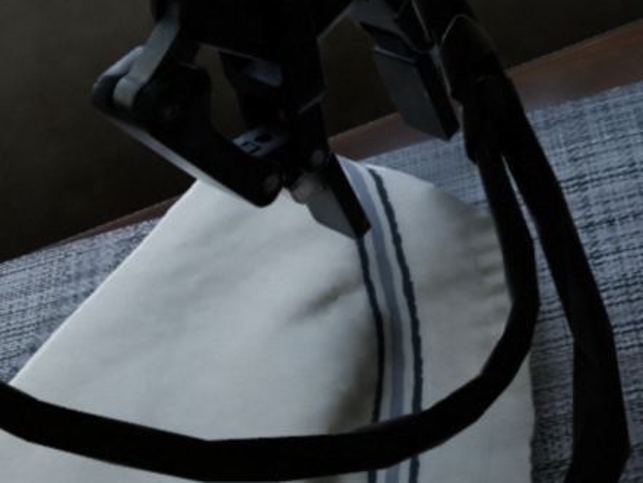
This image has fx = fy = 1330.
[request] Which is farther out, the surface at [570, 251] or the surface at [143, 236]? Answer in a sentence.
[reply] Comparing the surface at [143, 236] and the surface at [570, 251], the more distant object is the surface at [143, 236].
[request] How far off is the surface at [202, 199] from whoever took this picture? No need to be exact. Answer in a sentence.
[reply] The z-distance from the camera to the surface at [202, 199] is 50 cm.
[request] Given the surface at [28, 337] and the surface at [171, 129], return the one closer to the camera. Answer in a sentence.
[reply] Between the surface at [28, 337] and the surface at [171, 129], the lens is nearest to the surface at [171, 129].
